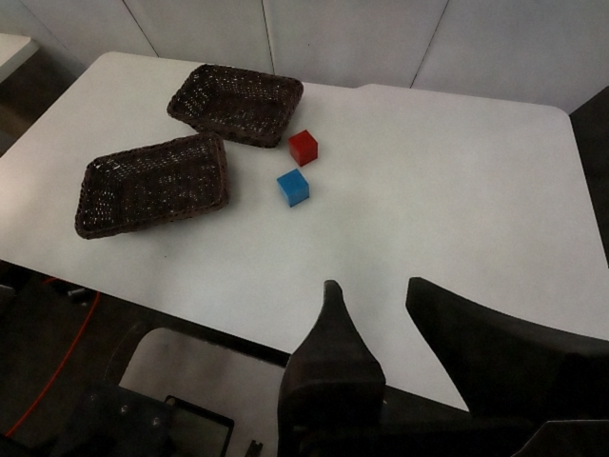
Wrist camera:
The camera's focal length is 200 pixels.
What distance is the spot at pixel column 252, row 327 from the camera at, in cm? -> The camera is 36 centimetres from the spot at pixel column 252, row 327.
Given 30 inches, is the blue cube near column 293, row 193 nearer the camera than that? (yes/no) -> yes
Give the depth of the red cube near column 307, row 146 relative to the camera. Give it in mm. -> It's about 435 millimetres away.
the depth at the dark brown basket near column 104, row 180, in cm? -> Looks like 44 centimetres.
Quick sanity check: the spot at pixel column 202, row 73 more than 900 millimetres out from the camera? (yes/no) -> no
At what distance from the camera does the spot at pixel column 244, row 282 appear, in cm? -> About 39 centimetres from the camera.
